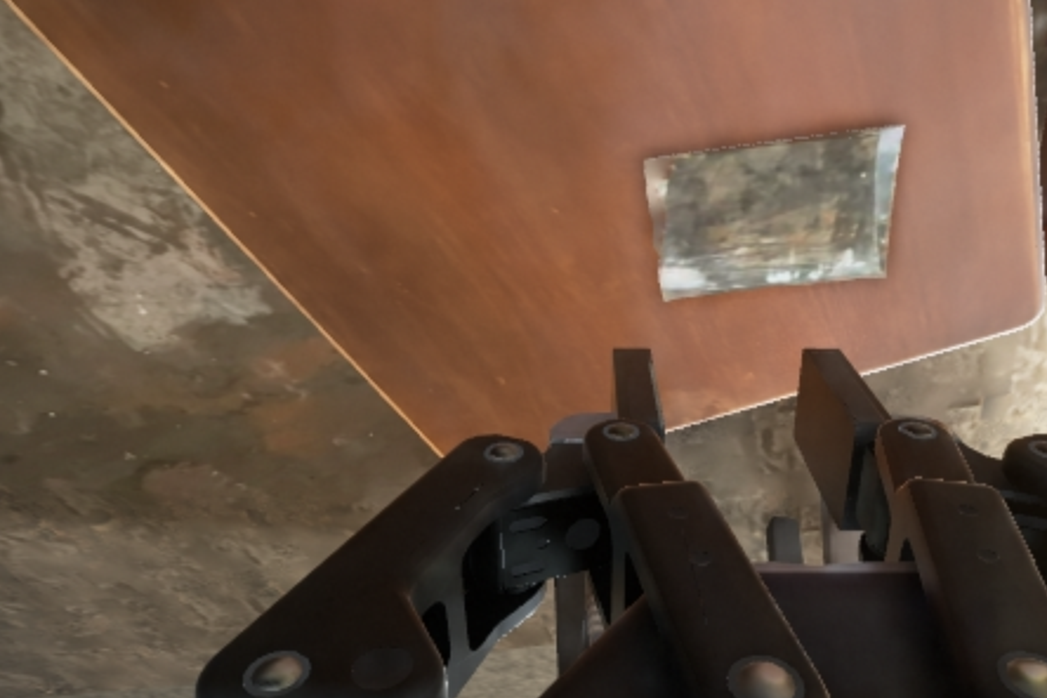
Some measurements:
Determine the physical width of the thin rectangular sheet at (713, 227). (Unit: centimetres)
roughly 12.7 cm
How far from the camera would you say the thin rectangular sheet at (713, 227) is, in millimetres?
roughly 427 mm
